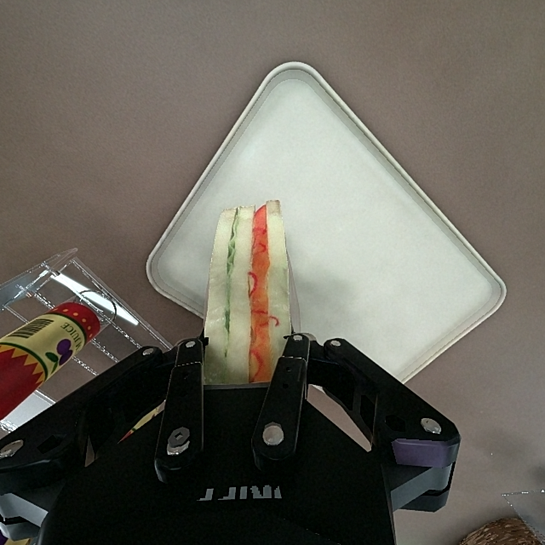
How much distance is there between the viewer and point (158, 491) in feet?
0.17

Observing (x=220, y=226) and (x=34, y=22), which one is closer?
(x=220, y=226)

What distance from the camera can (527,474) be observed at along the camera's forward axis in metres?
0.46

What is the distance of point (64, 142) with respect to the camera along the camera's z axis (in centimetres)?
20.9

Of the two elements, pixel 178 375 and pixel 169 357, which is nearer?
pixel 178 375

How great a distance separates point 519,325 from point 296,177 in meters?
0.38

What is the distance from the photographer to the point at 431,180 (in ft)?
0.78

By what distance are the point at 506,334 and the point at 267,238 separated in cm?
39.9

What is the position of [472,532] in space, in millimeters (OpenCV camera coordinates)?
(485, 632, 535)

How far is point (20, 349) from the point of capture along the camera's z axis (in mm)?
169

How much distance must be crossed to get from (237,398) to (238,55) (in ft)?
0.86

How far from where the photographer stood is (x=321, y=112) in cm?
20.7

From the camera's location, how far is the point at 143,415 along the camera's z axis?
101mm

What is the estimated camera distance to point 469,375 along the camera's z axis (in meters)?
0.34

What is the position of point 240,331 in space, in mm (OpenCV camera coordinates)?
(-18, 33, 122)

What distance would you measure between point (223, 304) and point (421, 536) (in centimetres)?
82.8

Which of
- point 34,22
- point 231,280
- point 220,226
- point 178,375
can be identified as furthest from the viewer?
point 34,22

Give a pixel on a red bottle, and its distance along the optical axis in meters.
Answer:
[69,320], 0.209 meters
